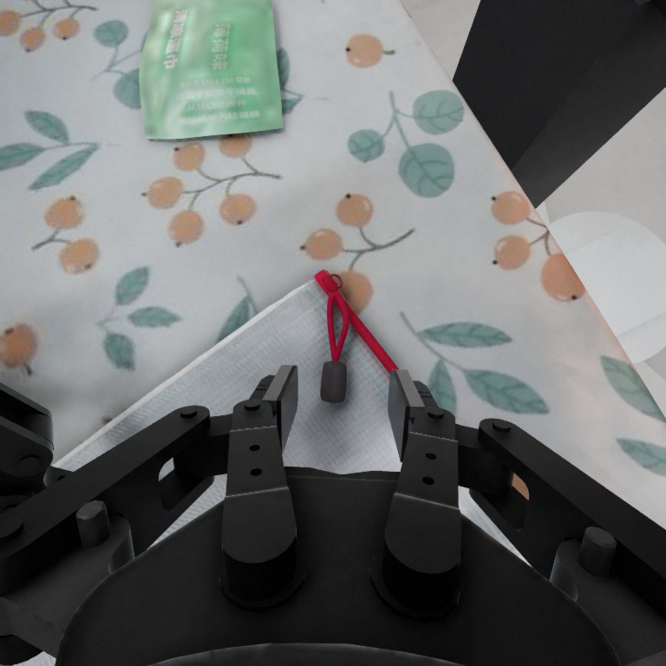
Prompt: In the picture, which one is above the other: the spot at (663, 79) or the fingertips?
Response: the spot at (663, 79)

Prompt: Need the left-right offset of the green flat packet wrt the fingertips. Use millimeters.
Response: left by 85

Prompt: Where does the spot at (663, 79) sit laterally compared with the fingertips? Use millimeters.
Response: right by 293

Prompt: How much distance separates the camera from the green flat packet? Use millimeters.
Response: 210

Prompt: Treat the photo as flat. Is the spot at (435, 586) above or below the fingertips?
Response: below

